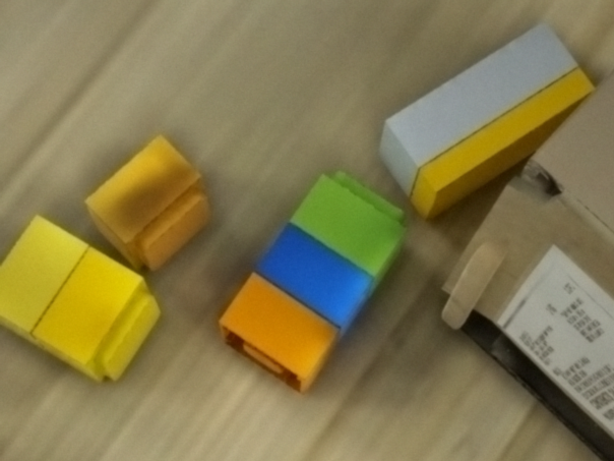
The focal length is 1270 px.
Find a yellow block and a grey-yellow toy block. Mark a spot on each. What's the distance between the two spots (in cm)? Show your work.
Yellow block: pixel (74, 278), depth ≈ 38.3 cm
Grey-yellow toy block: pixel (464, 148), depth ≈ 40.3 cm
Gap across the image ≈ 12.6 cm
Depth gap = 40.3 - 38.3 = 2.0 cm
Total distance = √(gap across the image² + depth gap²) = √(12.6² + 2.0²) = 12.8 cm
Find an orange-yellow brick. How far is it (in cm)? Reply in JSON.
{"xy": [151, 215], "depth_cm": 39.0}
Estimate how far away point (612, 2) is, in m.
0.455
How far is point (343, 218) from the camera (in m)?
0.394
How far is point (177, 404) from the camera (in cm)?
40.9
